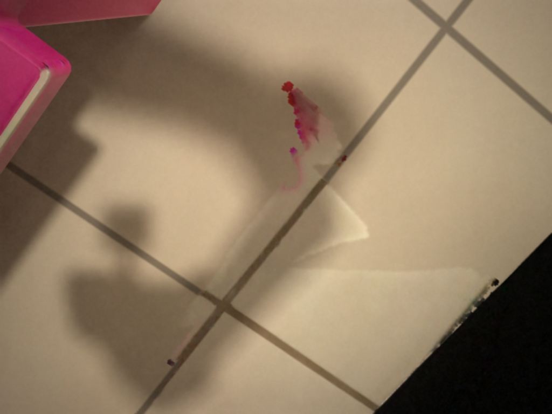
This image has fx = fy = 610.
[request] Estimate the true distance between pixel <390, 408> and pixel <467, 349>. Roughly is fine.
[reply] 6 inches
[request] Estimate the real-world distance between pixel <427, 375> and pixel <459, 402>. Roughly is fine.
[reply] 4 inches
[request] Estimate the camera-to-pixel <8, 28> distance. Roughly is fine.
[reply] 11 inches
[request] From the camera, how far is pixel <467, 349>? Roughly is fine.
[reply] 31 inches
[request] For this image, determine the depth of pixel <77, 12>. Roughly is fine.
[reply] 19 inches
